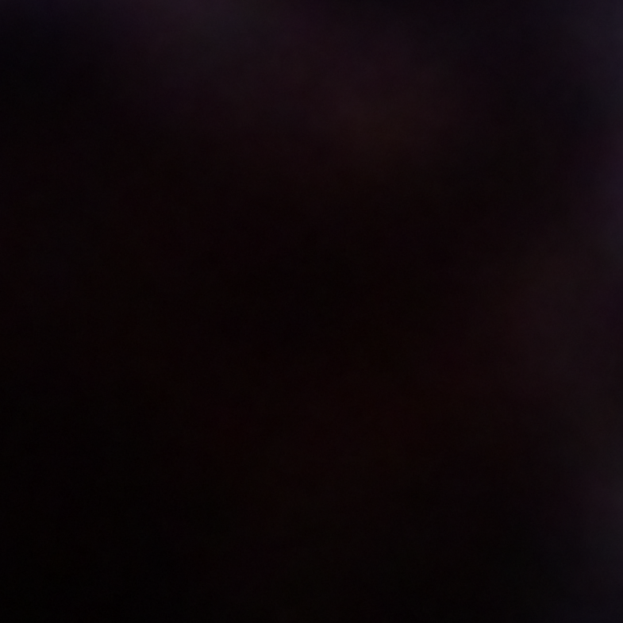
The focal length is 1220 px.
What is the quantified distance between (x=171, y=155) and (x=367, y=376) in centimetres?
1.8

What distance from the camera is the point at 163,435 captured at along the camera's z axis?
0.07 metres

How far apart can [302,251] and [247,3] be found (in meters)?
0.01

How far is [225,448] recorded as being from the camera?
0.243ft

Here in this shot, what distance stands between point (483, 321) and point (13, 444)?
1.15 inches

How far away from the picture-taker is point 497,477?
0.07m

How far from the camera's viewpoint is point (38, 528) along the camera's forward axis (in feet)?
0.24

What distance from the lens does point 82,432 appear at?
0.07 meters

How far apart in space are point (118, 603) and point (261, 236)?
25 millimetres

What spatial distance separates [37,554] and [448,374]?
28 millimetres

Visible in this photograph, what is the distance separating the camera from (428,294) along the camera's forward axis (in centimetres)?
7.2

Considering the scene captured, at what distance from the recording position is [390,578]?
0.251ft

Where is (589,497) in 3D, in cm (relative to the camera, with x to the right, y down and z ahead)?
(1.7, 1.1, 7.6)

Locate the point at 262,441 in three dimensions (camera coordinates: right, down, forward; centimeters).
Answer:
(-0.3, 0.8, 7.4)

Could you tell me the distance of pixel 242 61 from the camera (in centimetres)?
6.9

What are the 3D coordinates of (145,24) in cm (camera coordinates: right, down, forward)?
(-0.9, -1.6, 6.8)

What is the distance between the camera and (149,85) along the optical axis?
6.9 cm
